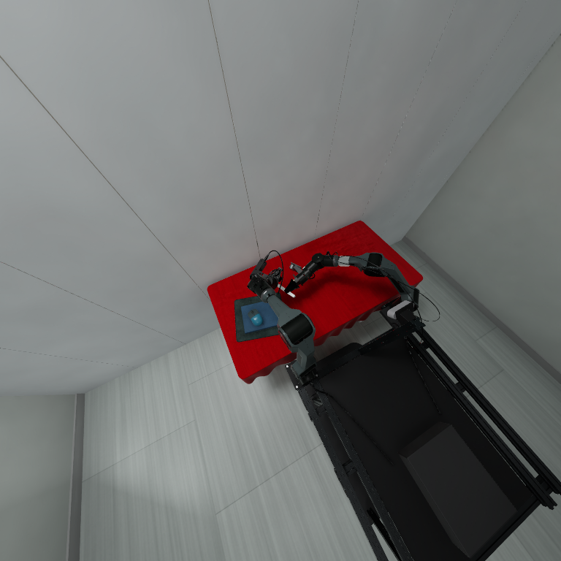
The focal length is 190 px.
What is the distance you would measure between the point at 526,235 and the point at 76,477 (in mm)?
3552

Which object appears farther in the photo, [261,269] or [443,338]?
[443,338]

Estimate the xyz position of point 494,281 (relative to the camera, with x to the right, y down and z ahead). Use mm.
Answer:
(1851, 9, 1621)

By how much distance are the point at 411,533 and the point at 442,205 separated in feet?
7.194

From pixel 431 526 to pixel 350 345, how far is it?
2.986 feet

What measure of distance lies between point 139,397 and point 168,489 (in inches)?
25.89

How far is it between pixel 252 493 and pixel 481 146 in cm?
290.5

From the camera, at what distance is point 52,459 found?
1203 mm

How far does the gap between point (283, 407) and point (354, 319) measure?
37.25 inches

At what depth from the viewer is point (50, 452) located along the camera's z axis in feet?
3.948

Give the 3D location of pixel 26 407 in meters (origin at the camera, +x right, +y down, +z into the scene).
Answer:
(-1.607, 0.802, 1.188)

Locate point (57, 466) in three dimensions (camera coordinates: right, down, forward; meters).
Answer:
(-1.437, 1.197, 1.209)

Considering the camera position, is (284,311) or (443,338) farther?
(443,338)

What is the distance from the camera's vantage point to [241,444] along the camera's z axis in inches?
53.64

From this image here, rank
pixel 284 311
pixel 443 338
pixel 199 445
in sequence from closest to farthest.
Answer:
pixel 284 311, pixel 199 445, pixel 443 338

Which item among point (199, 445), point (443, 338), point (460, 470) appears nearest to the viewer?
point (460, 470)

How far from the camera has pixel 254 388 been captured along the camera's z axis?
153.8 cm

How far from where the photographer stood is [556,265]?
1276mm

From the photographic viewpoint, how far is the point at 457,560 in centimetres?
61.9

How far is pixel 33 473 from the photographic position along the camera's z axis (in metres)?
1.098

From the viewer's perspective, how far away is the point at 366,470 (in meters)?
0.734

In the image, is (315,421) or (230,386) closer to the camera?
(315,421)

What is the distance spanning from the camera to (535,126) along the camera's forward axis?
1136mm
